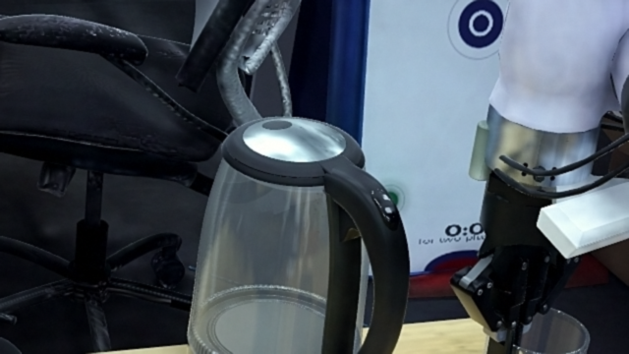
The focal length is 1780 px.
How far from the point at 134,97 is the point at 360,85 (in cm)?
61.6

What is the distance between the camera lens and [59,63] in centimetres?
274.0

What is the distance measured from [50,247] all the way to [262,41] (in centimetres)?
83.0

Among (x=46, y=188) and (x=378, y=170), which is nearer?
(x=46, y=188)

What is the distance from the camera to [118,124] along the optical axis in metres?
2.579

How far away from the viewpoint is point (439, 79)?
3237mm

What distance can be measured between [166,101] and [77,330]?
0.674 meters

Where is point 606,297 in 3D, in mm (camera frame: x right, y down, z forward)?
(551, 227, 3346)

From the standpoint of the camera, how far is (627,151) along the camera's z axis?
3.232 meters

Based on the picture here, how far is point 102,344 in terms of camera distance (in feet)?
9.089

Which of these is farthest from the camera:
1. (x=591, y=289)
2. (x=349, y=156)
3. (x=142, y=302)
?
(x=591, y=289)

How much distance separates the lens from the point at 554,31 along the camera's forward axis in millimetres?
1311

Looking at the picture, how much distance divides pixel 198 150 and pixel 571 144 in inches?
51.65

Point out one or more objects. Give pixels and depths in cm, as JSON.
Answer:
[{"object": "office chair", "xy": [68, 101], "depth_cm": 260.1}, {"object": "kettle", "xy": [291, 232], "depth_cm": 147.9}]

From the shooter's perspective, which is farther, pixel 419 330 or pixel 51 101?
pixel 51 101

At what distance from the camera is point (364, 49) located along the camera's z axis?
10.398ft

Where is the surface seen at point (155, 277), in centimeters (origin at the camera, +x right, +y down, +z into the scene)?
(-28.8, 18.3, 322.5)

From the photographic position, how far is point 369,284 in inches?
129.50
